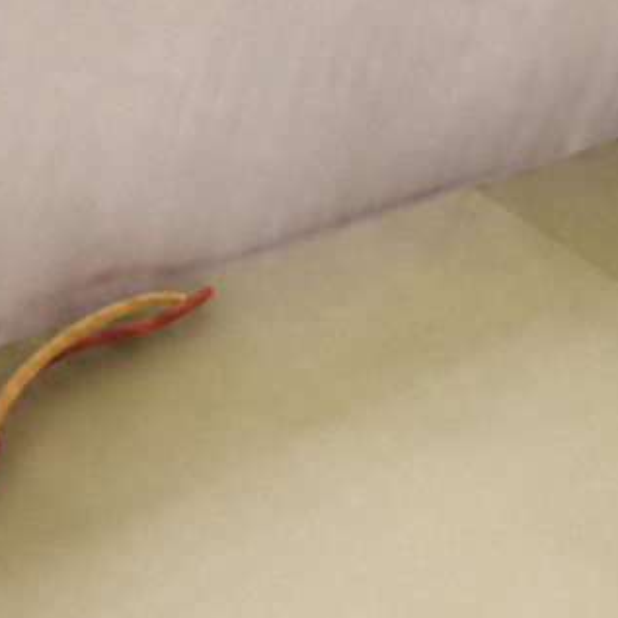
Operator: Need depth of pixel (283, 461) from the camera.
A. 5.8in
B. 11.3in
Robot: B
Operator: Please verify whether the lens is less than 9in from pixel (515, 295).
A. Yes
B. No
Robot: B
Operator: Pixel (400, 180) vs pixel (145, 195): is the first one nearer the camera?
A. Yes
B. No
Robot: B
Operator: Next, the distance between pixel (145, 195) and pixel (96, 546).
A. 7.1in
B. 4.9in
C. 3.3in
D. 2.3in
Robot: C
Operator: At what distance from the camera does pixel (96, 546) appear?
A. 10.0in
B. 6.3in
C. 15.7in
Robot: A
